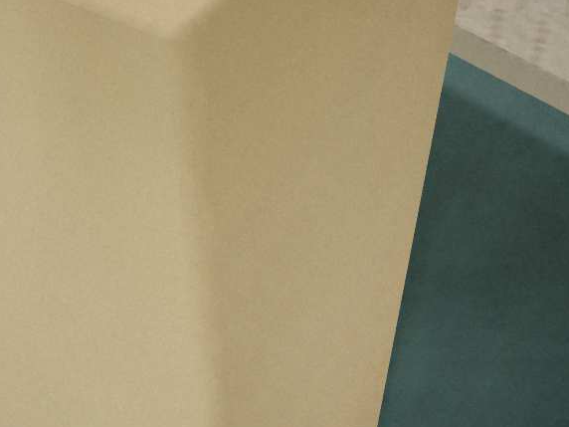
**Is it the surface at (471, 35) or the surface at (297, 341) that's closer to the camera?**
the surface at (297, 341)

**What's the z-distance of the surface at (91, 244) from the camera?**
275 mm

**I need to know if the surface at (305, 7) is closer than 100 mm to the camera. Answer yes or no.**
no

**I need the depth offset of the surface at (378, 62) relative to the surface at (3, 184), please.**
48 mm

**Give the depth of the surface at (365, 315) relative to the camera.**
474 mm

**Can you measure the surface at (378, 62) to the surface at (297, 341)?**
119 mm

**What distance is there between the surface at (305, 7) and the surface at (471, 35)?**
707 mm

